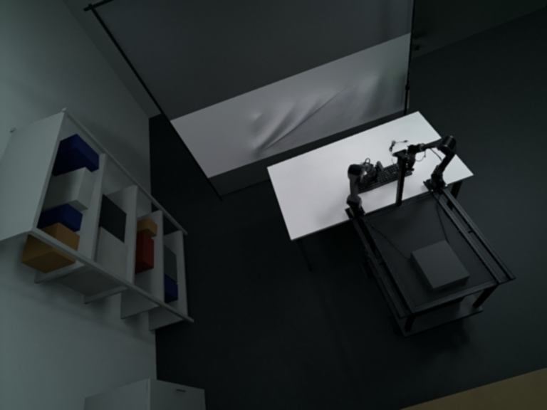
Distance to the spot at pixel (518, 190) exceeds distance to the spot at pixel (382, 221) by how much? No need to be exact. 2 feet
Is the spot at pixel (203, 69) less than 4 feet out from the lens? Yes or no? No
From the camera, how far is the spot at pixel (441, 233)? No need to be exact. 7 feet
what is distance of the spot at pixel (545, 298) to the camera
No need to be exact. 8 feet
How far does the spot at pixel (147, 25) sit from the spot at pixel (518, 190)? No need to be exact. 11 feet
